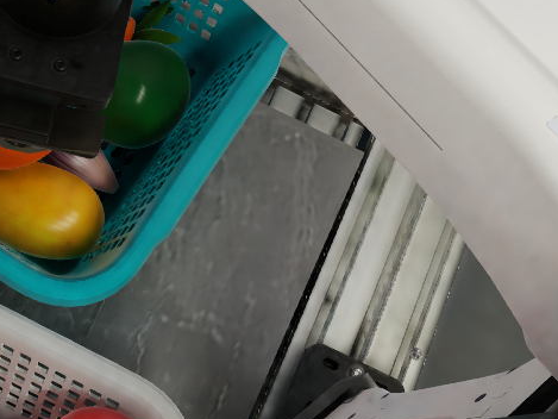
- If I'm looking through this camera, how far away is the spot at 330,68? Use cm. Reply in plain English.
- It's roughly 24.5 cm from the lens.
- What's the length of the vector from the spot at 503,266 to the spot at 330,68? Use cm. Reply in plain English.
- Roughly 6.3 cm.
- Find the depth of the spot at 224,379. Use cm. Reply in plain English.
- About 63.8 cm.
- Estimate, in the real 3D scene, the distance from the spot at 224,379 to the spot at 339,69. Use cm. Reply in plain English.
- The distance is about 42.4 cm.
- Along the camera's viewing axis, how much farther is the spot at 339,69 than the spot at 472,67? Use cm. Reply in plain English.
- That's about 3.4 cm.
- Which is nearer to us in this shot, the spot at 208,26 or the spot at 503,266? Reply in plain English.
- the spot at 503,266
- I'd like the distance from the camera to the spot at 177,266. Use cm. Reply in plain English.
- Approximately 65.5 cm.
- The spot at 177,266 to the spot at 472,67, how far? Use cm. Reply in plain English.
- 46.4 cm
